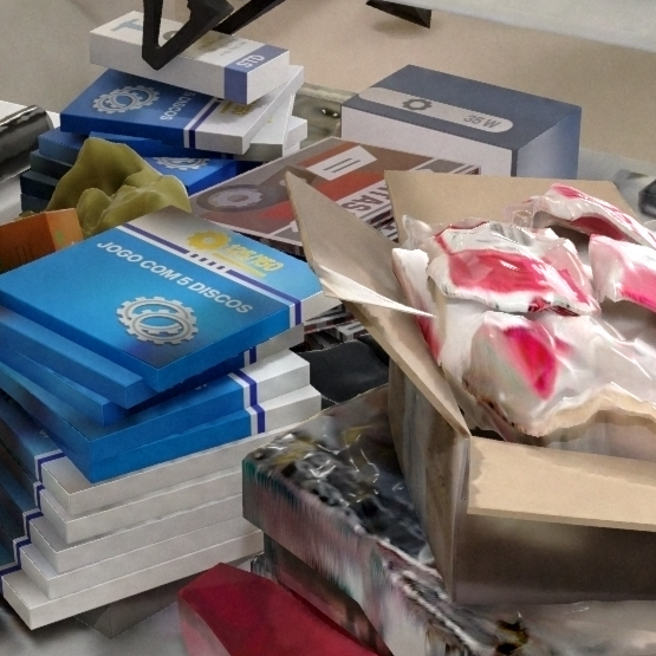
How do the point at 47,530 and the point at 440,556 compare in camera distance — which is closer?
the point at 440,556

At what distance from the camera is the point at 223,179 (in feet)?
4.365

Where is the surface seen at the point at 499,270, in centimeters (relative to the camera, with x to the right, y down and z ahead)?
(6.7, -2.3, 81.4)

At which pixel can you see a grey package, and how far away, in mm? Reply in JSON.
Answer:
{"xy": [576, 648], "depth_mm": 805}

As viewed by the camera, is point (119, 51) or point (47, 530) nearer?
point (47, 530)

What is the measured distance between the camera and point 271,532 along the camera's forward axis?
0.927 m

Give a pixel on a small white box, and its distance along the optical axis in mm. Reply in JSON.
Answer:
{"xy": [121, 51], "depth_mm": 1366}

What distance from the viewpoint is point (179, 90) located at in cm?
138.2

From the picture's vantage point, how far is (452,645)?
0.813 meters

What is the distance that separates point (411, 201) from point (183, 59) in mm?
425

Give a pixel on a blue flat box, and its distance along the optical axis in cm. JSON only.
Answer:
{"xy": [92, 292], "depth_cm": 101.9}

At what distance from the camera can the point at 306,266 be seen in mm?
1043

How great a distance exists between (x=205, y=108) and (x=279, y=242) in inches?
7.73

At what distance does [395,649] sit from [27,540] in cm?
23.0

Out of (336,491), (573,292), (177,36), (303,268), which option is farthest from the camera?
(177,36)

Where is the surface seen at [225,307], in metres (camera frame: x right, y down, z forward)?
(-0.049, -0.010, 1.004)

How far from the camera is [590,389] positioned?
0.786m

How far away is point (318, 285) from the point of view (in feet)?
3.361

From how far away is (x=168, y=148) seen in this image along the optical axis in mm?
1335

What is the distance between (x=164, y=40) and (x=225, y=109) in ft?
0.198
